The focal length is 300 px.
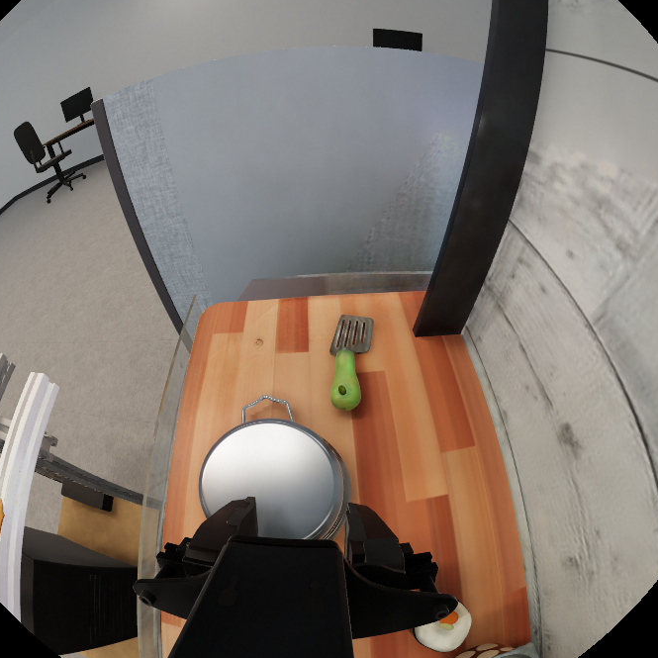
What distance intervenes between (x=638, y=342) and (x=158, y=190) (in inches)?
16.21

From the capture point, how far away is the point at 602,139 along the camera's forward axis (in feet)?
0.228

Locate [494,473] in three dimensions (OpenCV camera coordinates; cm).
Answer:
(11.8, 10.4, 17.3)

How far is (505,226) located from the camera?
0.535 ft

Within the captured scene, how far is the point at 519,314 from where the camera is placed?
16.2cm

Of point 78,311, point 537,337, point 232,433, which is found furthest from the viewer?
point 78,311

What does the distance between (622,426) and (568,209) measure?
105 mm

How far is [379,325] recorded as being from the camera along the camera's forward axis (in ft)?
0.861

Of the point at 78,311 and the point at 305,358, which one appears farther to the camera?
the point at 78,311

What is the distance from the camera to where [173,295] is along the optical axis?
0.388 meters

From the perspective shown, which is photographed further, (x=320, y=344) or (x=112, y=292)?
(x=112, y=292)

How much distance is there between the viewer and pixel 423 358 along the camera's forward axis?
9.38 inches

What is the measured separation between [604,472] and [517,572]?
0.104m

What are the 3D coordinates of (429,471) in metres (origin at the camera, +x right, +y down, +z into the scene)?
(0.069, 0.098, 0.180)

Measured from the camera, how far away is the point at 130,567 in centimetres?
32.6

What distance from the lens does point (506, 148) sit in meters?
0.125

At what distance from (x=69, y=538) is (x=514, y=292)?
85.4cm
